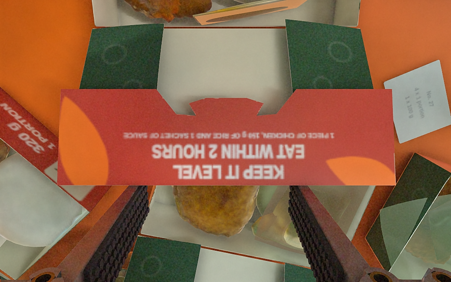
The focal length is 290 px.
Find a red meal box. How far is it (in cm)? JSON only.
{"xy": [233, 97], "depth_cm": 17.9}
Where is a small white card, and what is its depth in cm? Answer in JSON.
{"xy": [421, 92], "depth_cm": 25.9}
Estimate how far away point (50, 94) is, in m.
0.26
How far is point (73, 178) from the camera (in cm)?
15.7
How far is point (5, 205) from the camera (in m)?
0.24
